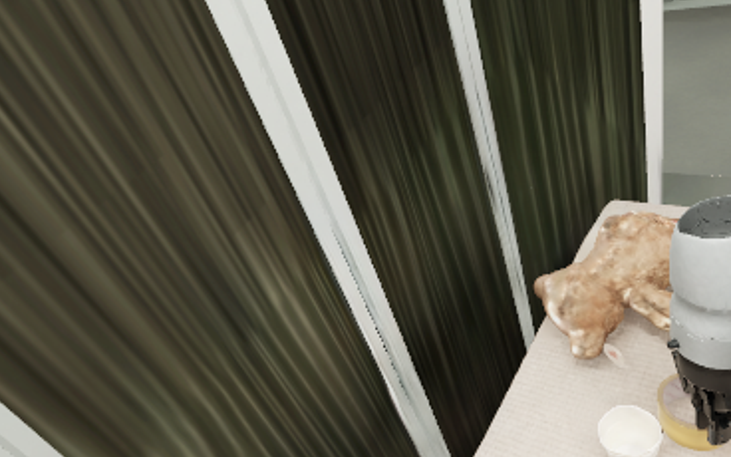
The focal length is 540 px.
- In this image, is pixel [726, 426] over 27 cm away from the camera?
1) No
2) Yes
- 2
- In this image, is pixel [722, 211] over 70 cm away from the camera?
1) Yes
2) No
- 2
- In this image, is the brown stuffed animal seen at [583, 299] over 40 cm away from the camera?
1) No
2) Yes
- 2
